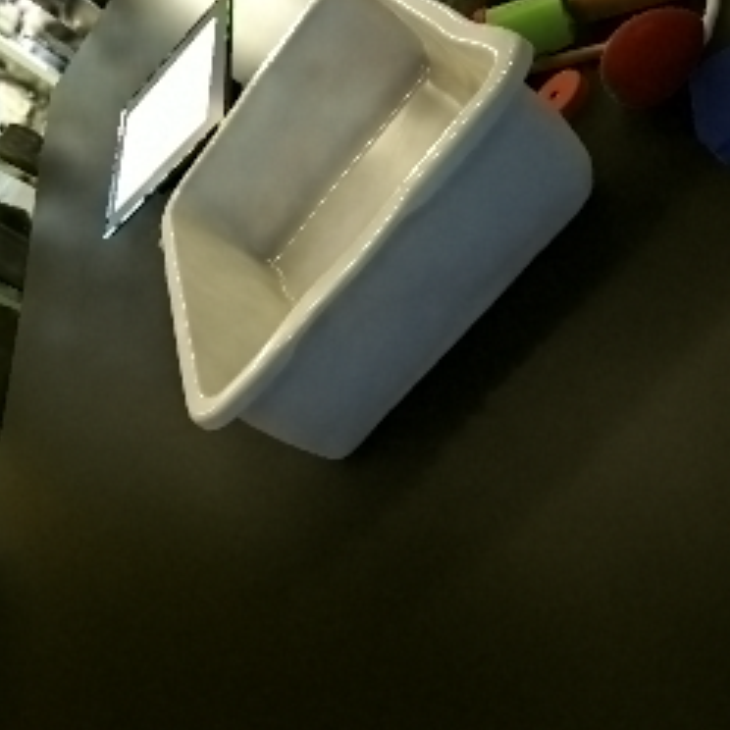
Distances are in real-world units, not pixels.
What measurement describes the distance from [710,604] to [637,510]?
5.3cm

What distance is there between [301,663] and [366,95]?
474 millimetres

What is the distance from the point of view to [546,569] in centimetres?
39.0

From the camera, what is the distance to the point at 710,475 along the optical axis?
0.354 m

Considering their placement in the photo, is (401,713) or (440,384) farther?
(440,384)

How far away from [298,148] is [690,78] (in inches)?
14.44

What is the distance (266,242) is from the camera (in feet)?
2.565

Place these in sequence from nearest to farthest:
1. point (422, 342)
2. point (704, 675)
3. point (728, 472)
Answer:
1. point (704, 675)
2. point (728, 472)
3. point (422, 342)

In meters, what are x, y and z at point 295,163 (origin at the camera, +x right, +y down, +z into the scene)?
(-0.062, -0.173, 0.756)

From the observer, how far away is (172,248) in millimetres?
685

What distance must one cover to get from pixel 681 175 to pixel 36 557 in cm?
75.0

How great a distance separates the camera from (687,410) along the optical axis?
37.8cm

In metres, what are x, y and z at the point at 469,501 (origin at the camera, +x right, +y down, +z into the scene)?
(0.052, 0.070, 0.447)

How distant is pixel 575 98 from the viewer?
540mm

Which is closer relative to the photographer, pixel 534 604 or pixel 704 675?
pixel 704 675

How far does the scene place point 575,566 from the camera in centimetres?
37.9

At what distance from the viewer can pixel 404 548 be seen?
0.466 m
